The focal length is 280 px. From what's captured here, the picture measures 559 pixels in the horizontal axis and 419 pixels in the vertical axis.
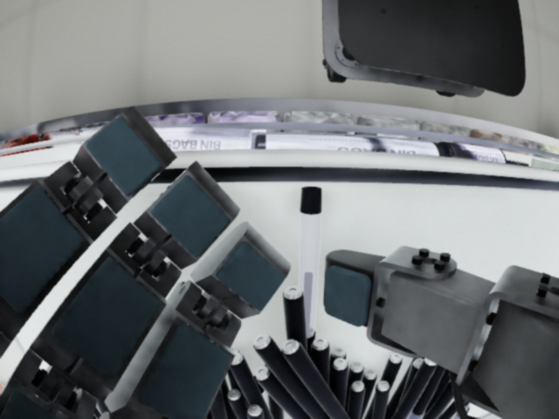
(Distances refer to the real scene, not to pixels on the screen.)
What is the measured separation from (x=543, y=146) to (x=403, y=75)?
0.708m

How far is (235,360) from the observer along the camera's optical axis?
4.93 inches

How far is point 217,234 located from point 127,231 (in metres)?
0.031

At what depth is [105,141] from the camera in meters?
0.073

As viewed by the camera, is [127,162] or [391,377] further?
[391,377]

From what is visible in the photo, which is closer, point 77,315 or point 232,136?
point 77,315

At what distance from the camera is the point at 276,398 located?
0.120m

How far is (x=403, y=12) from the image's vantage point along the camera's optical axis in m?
0.472

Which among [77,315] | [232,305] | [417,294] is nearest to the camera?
[77,315]

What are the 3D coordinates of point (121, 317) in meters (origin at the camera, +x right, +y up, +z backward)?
(-0.046, -0.031, -0.069)

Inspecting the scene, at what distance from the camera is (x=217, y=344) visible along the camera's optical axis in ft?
0.287

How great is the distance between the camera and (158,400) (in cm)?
6.4

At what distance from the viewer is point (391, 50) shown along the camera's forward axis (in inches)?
19.69

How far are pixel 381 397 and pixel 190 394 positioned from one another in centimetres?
12.9

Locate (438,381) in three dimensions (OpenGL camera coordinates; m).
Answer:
(0.104, -0.113, -0.140)

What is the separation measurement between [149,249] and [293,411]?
0.114 meters

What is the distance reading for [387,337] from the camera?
92mm
